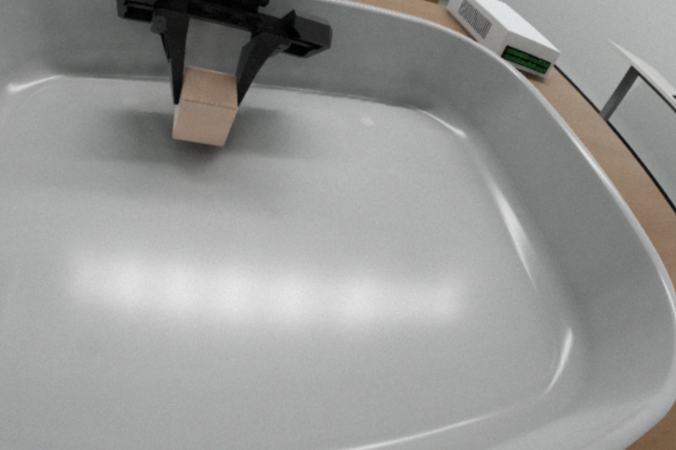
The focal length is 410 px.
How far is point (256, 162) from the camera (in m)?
0.35
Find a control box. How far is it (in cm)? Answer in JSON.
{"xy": [494, 27], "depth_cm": 70.7}
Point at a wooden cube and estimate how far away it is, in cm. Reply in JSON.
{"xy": [203, 91], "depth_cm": 31.0}
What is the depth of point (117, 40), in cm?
39.0
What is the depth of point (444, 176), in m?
0.41
